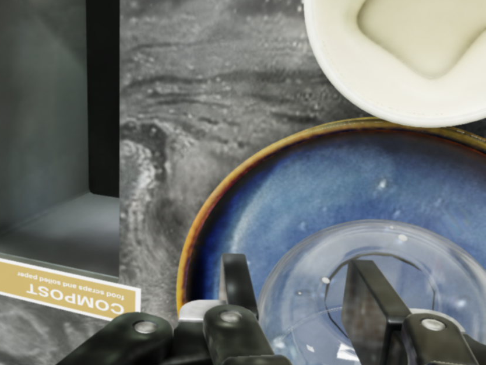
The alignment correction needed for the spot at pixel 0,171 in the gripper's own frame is 20.3 cm left and 4.0 cm down.
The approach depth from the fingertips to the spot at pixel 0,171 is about 30.6 cm.
